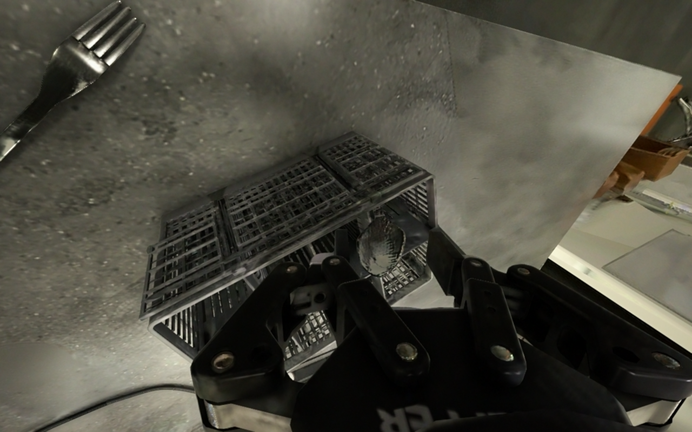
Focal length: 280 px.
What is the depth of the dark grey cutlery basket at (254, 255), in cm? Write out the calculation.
Physical size ≈ 22.6 cm
Opposite edges: (141, 320), (436, 189)
Size in pixels = √((436 − 141)² + (320 − 189)²) = 323 px
Distance from the camera = focal length × physical size ÷ size in pixels = 280 × 22.6 ÷ 323 = 19.6 cm
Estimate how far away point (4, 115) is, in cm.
17.0
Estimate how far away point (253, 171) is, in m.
0.266
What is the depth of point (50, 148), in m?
0.188
